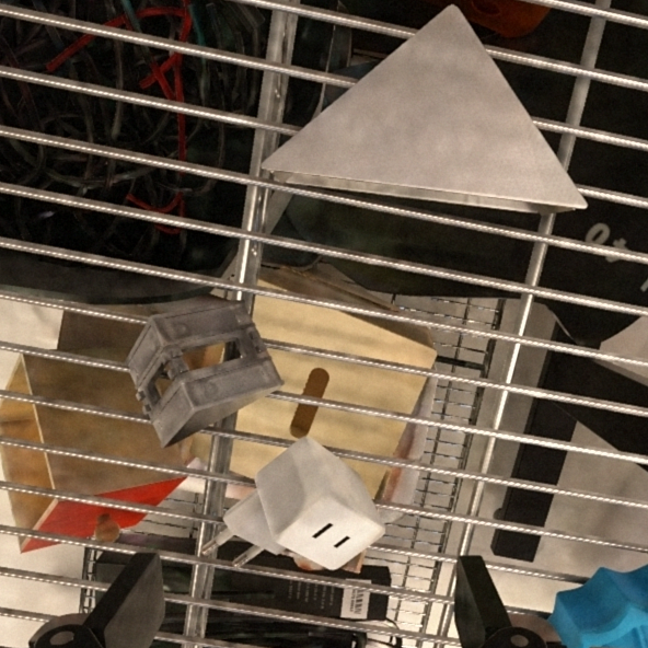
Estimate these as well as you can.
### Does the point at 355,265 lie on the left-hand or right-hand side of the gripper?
That's right.

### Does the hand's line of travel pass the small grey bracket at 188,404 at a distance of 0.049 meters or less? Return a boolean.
false

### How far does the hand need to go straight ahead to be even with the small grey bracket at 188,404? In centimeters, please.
About 3 centimeters, forward only.

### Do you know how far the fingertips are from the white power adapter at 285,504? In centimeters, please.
It measures 3 centimeters.

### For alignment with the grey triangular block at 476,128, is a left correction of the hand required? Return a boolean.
false

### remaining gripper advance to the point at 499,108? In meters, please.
That'd be 0.03 meters.

